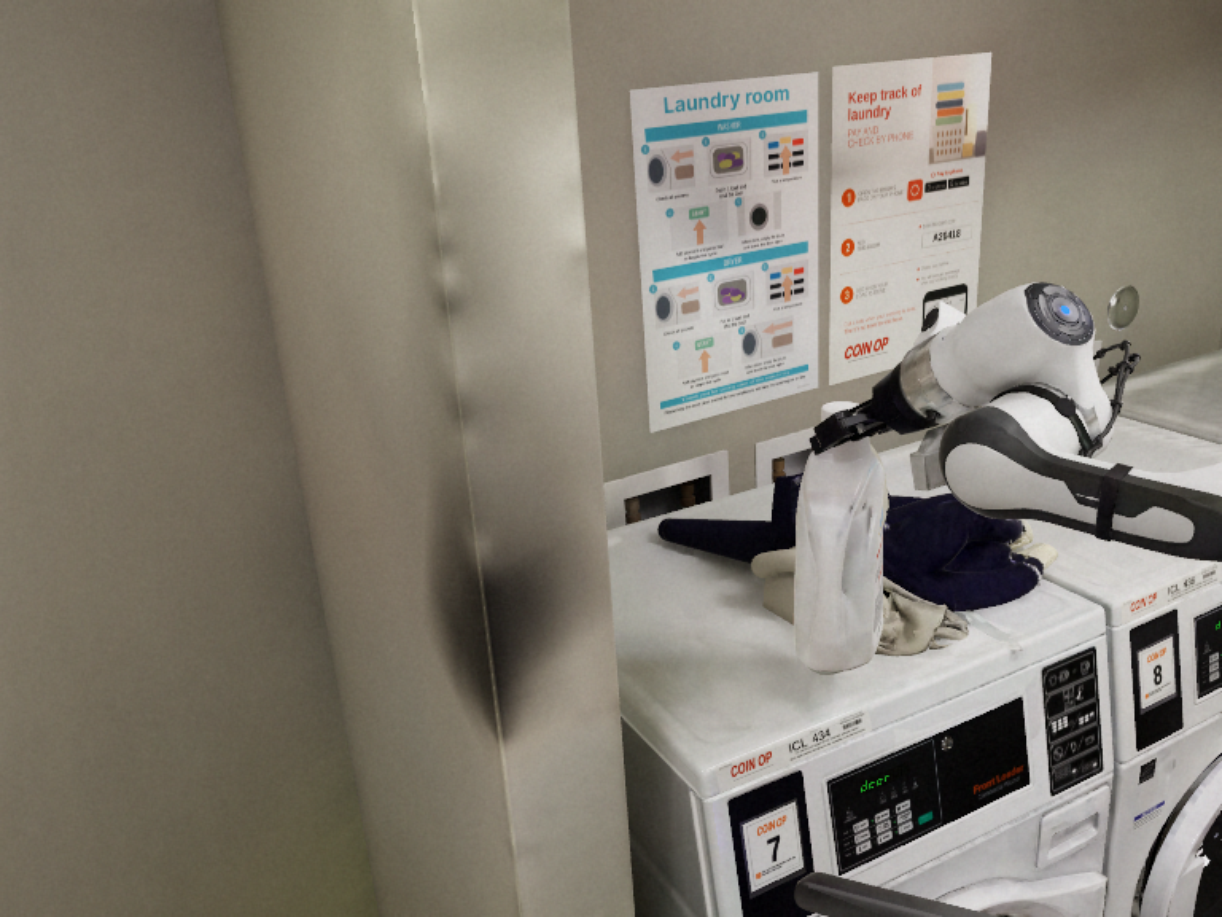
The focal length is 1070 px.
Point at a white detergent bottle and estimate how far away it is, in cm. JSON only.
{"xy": [856, 515], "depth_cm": 122.4}
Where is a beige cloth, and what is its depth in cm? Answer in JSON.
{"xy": [917, 621], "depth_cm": 145.4}
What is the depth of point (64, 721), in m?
1.586
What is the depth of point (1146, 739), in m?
1.596
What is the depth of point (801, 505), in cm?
125.8
